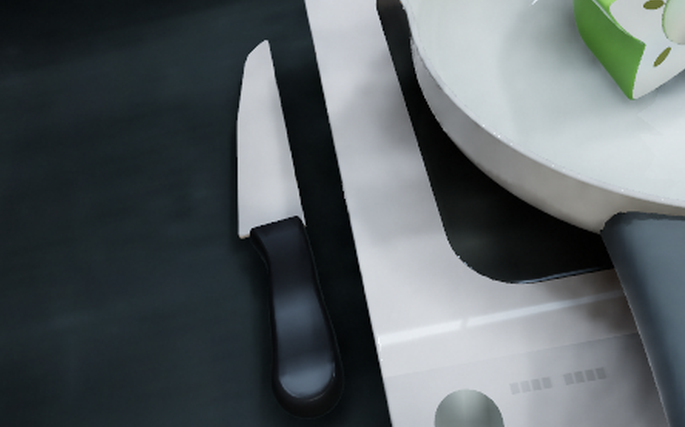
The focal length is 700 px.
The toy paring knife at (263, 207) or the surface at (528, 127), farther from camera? toy paring knife at (263, 207)
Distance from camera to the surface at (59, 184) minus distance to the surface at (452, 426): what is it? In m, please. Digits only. 0.088
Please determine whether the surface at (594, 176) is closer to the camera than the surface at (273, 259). yep
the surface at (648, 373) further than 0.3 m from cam nope
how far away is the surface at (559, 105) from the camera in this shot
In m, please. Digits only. 0.175
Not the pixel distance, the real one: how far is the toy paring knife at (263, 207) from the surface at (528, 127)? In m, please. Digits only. 0.078
